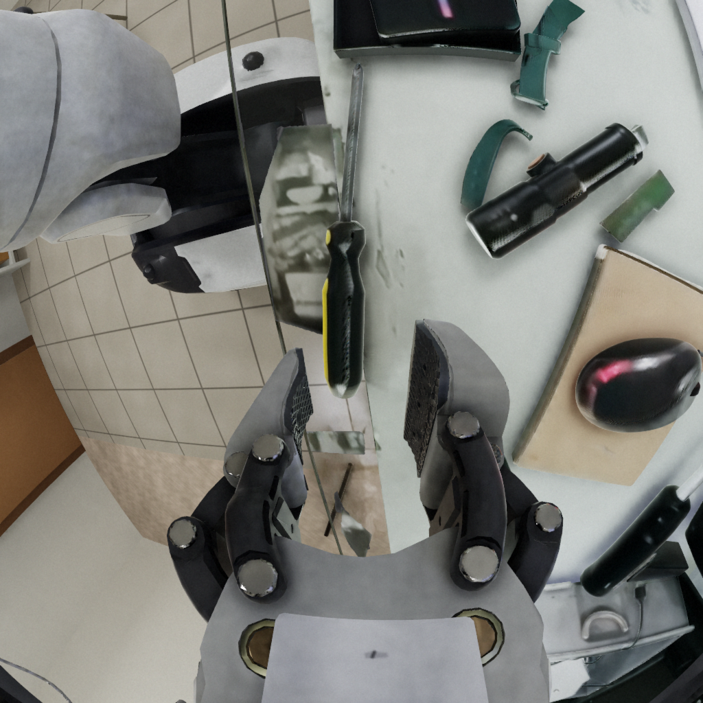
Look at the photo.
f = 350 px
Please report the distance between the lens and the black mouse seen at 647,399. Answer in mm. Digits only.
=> 144
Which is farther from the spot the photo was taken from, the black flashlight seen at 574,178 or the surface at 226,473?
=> black flashlight seen at 574,178
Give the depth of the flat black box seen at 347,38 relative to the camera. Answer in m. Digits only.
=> 0.136
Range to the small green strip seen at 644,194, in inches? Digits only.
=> 5.2
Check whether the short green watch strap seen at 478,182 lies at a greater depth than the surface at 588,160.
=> Yes
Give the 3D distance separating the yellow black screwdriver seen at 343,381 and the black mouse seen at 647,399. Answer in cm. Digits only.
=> 17.7
